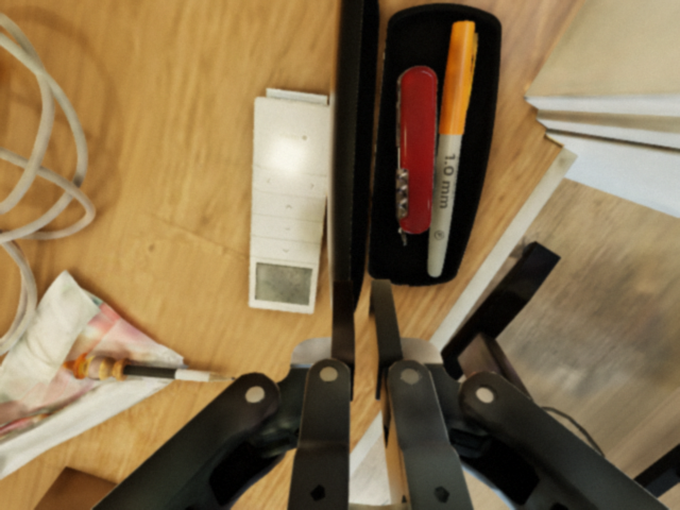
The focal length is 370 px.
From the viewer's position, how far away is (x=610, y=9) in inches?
6.46

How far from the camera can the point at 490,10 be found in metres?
0.192

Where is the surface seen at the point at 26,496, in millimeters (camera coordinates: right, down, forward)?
(-291, 224, 345)

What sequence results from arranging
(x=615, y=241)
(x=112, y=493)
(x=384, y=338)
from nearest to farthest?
(x=112, y=493) → (x=384, y=338) → (x=615, y=241)

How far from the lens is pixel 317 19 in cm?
19.6

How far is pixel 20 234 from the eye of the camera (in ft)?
0.657

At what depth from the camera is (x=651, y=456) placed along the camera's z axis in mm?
1314

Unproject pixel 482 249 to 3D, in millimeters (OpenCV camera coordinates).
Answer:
(93, -4, 243)

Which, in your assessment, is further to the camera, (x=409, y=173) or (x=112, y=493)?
(x=409, y=173)

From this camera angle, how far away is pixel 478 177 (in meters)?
0.218

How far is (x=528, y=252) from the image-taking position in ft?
3.090

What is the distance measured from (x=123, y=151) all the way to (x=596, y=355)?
1367 millimetres

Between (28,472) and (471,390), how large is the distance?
423 mm

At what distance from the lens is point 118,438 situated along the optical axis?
0.314m

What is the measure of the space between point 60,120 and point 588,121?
279 millimetres

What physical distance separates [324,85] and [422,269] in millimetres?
128

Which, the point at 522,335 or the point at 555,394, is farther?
the point at 555,394
